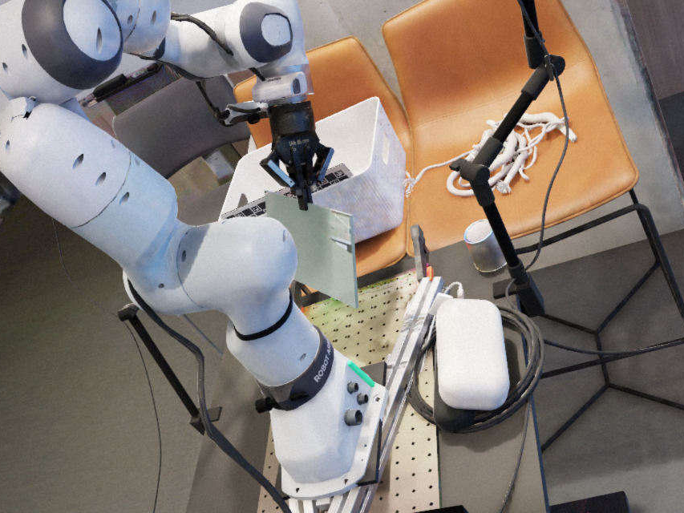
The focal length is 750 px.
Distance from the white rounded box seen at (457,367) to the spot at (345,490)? Best guess: 0.232 m.
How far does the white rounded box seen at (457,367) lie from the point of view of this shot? About 1.014 m.
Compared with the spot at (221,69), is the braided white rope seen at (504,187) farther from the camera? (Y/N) Y
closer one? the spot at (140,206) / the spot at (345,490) The spot at (140,206), by the look of it.
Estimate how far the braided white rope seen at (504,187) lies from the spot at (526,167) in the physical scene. Close to 0.075 m.
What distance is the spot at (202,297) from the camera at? Maybe 0.920 m.
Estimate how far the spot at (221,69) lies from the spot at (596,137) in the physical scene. They're about 0.736 m apart.
